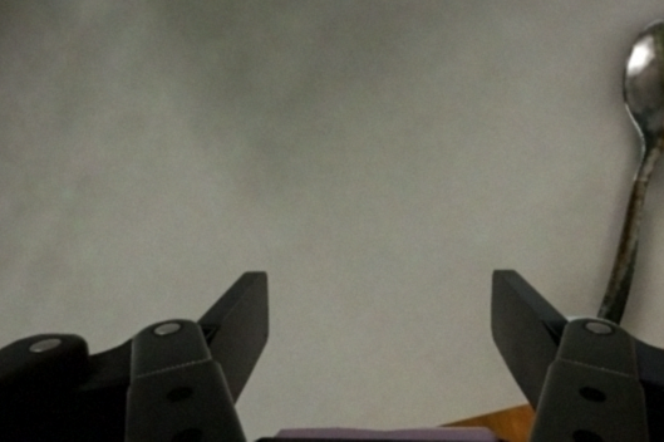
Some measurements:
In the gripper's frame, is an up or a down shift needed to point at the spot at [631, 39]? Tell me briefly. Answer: Shift up.
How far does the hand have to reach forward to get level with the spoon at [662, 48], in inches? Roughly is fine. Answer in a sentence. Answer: Along where the gripper points, the separation between its tips and the spoon is 2in.
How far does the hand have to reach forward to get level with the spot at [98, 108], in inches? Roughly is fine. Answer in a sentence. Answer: Along where the gripper points, the separation between its tips and the spot at [98, 108] is 3in.
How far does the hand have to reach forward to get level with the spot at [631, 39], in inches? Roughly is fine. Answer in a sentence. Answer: Along where the gripper points, the separation between its tips and the spot at [631, 39] is 2in.
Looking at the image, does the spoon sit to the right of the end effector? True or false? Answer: true
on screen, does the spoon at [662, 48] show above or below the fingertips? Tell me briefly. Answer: The spoon at [662, 48] appears above the fingertips in the 2D image.
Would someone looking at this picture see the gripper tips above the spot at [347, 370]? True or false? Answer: True.
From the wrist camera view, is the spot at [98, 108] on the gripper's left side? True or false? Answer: true
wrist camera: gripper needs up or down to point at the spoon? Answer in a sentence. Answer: Aiming the end effector at the spoon requires, in the camera image, a move up.
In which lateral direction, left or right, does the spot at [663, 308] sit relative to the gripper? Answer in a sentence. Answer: From the hand's current position, the spot at [663, 308] is to the right.
